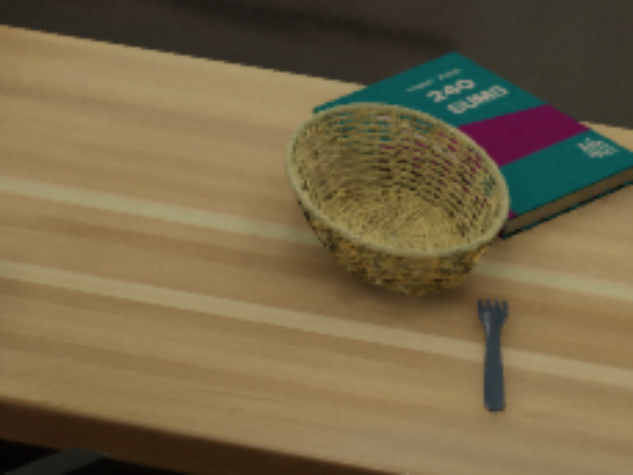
<question>Guess how far the woven basket @ (382, 249) is from the lens. Answer in a sentence.</question>
<answer>The woven basket @ (382, 249) is at a depth of 4.39m.</answer>
<question>Guess how far the point at (598, 313) is from the lens. Answer in a sentence.</question>
<answer>The point at (598, 313) is at a depth of 4.42m.</answer>
<question>Guess how far the point at (1, 443) is from the lens. Answer in a sentence.</question>
<answer>The point at (1, 443) is at a depth of 4.33m.</answer>
<question>Guess how far the point at (438, 86) is from the lens. Answer in a sentence.</question>
<answer>The point at (438, 86) is at a depth of 4.70m.</answer>
<question>Guess how far the point at (106, 423) is from the lens. Answer in a sentence.</question>
<answer>The point at (106, 423) is at a depth of 4.26m.</answer>
<question>Guess how far the point at (81, 266) is from the lens. Answer in a sentence.</question>
<answer>The point at (81, 266) is at a depth of 4.46m.</answer>
